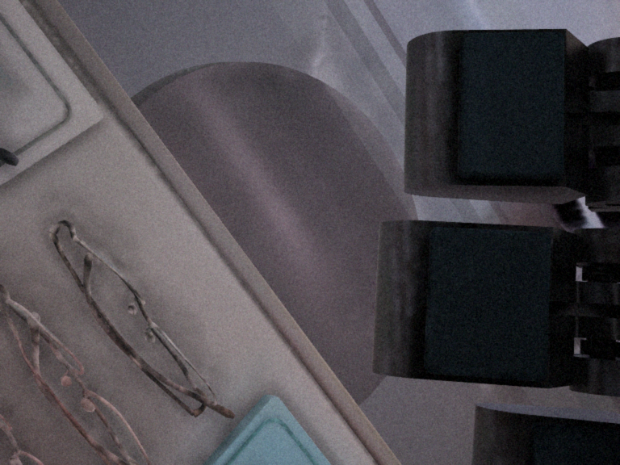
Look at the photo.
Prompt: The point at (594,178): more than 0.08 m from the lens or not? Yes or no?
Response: yes

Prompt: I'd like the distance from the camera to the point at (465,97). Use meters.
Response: around 0.108 m

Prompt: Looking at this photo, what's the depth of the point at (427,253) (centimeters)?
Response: around 11.1 cm

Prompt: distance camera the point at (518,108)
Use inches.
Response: around 4.2 in

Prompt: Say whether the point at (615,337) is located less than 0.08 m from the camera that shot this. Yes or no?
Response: no

